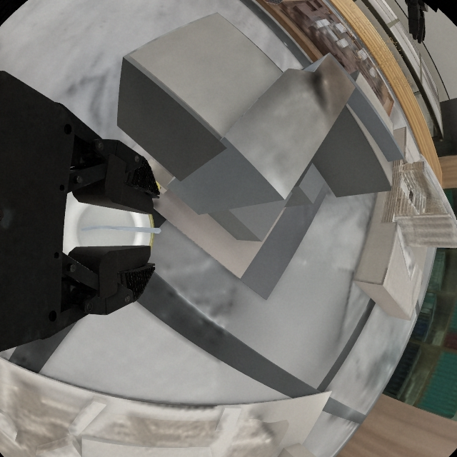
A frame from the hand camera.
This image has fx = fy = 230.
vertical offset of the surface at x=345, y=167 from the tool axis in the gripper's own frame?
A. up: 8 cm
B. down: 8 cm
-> A. up: 8 cm
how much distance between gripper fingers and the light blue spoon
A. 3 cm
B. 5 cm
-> A. 3 cm
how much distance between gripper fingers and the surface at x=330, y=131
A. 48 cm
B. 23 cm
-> B. 23 cm
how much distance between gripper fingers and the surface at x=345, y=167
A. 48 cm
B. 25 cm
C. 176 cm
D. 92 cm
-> B. 25 cm
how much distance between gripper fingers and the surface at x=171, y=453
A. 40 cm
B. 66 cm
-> A. 40 cm
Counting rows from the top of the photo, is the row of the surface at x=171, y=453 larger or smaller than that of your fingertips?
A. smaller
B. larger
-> B. larger
